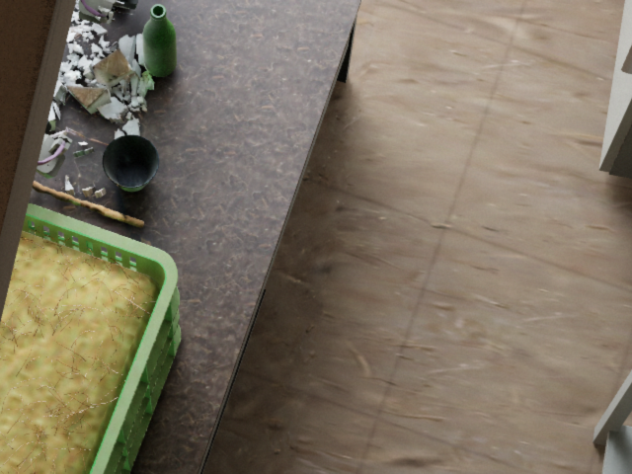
The distance between the lens and the dark grey pot at <122, 159> is 4.12m.
The distance of the green glass bottle at <159, 29> from the dark grey pot at <122, 159> is about 0.25m.
Along the camera's viewing axis, the wedge-shaped fragment at <80, 94> is 4.14m out.
The camera sees the brown stick at <102, 209> at a depth of 4.09m.
In this image, the depth of the angular fragment at <113, 74> is roughly 4.16m.
As the crow flies, the angular fragment at <113, 74> to the wedge-shaped fragment at <80, 94> is 0.07m.
A string stretched from point <124, 138> to point <51, 170> would measure 0.32m.
The camera is separated from the green glass bottle at <159, 29> by 4.02m.
